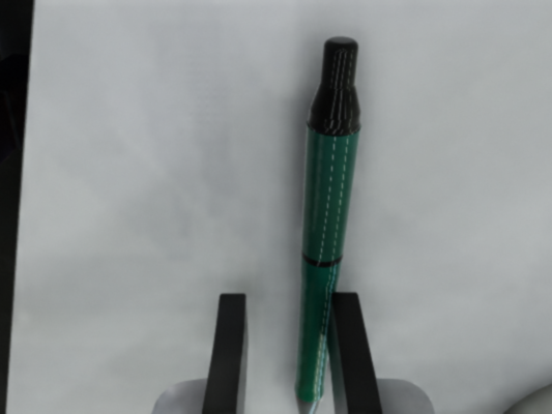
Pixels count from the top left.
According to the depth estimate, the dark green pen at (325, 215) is 10.9 cm from the camera.
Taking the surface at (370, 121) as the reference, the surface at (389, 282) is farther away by 2.8 cm.
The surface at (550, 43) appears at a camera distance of 10.2 cm.
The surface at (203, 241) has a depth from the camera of 13.3 cm.
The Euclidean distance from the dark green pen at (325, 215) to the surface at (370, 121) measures 2.6 cm.
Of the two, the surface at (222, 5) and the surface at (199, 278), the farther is the surface at (199, 278).
